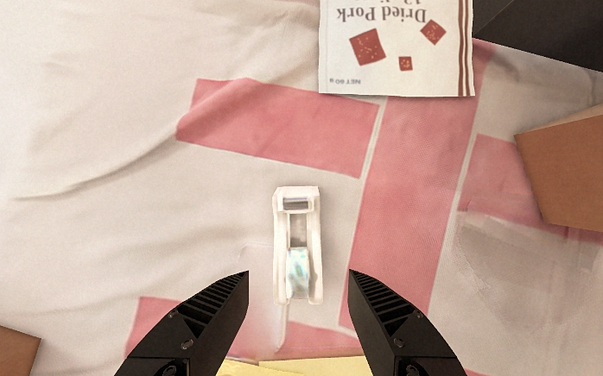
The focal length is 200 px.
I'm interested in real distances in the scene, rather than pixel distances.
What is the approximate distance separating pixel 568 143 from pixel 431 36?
0.545 ft

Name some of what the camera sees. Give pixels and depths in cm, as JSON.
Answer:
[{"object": "white tape dispenser", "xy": [296, 202], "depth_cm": 17.3}, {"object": "white snack packet", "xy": [382, 26], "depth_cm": 20.6}]

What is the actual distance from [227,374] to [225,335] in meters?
0.195

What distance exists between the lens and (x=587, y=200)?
0.578 feet

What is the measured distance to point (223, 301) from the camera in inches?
4.07

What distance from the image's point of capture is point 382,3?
208 millimetres

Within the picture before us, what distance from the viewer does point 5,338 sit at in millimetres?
229

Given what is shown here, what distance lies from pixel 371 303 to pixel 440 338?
0.028 metres

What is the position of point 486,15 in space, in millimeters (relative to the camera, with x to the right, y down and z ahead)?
(447, -417, 451)

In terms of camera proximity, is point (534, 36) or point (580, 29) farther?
point (534, 36)

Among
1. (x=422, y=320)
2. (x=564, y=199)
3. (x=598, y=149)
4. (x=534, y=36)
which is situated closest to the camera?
(x=422, y=320)

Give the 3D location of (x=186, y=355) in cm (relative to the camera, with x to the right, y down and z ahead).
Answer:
(-4.0, 5.9, 7.3)

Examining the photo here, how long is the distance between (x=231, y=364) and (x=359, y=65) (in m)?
0.361

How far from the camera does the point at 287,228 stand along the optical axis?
7.57 inches

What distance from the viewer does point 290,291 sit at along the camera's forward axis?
0.550 ft

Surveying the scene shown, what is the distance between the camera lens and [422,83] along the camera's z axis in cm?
20.8

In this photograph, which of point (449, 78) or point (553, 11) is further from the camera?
point (553, 11)

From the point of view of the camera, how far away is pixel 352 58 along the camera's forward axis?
0.209 meters
